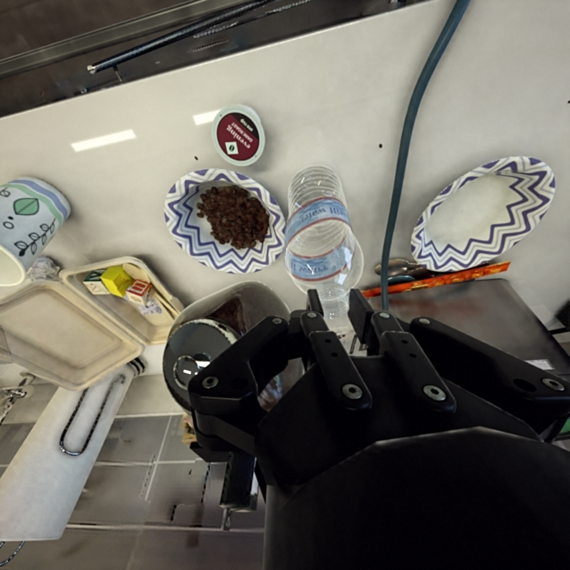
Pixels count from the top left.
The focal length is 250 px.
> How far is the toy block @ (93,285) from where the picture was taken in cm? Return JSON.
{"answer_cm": 39.1}
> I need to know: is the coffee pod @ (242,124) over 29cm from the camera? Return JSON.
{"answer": false}
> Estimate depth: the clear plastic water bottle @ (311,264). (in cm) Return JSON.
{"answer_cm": 18.2}
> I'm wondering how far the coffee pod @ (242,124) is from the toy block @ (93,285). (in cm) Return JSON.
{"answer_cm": 34.5}
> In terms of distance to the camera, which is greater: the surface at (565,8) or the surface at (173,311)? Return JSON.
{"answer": "surface at (173,311)"}
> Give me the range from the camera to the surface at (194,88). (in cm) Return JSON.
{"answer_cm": 23.9}
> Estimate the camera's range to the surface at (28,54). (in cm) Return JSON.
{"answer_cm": 25.4}
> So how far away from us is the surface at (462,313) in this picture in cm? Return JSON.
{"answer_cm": 37.8}
